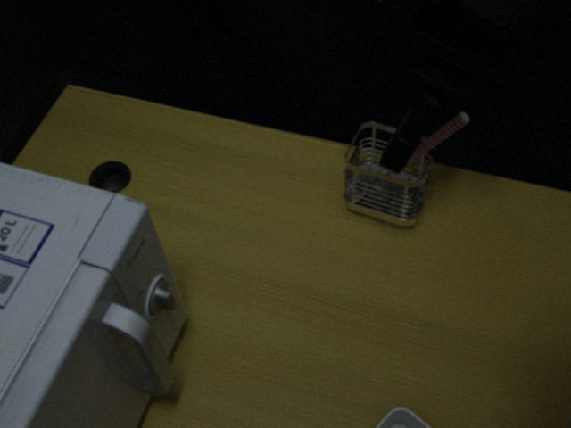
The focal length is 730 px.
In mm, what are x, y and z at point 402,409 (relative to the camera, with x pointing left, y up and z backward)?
(-125, -208, -772)

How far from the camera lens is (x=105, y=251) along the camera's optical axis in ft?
2.16

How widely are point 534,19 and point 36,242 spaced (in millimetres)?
494

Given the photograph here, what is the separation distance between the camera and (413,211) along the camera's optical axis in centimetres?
91.8

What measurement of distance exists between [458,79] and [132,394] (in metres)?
0.47

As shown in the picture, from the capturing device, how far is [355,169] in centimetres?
89.2

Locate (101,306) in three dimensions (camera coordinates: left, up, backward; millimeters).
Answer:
(165, -83, -650)

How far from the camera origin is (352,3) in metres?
0.71

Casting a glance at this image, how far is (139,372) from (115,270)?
0.549 ft

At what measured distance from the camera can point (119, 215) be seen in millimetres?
681

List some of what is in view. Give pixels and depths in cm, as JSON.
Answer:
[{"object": "red checked utensil handle", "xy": [459, 121], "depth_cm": 86.1}, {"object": "silver wire basket", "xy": [387, 206], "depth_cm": 92.4}]

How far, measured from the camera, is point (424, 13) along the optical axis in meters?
0.71

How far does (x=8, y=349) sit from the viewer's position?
0.61 metres

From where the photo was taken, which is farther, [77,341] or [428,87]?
[428,87]

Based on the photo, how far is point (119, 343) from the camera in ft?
2.33

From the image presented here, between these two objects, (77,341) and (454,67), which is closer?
(77,341)

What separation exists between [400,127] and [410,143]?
0.02 m
